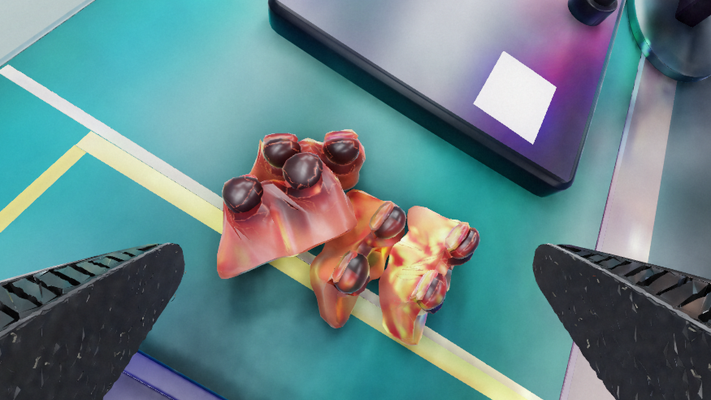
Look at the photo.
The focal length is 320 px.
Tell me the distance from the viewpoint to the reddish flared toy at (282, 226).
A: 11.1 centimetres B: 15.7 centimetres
B
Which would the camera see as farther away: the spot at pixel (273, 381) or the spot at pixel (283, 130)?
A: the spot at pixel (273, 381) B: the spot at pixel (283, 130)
B
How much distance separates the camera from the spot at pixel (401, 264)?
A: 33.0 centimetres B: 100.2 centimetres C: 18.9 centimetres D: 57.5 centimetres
C
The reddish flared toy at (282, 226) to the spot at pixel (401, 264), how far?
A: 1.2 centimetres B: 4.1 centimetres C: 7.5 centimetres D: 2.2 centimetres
C
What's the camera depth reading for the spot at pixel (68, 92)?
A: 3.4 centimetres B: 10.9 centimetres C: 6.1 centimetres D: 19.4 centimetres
D
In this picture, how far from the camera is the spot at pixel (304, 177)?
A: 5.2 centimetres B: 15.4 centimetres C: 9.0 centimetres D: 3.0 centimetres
B
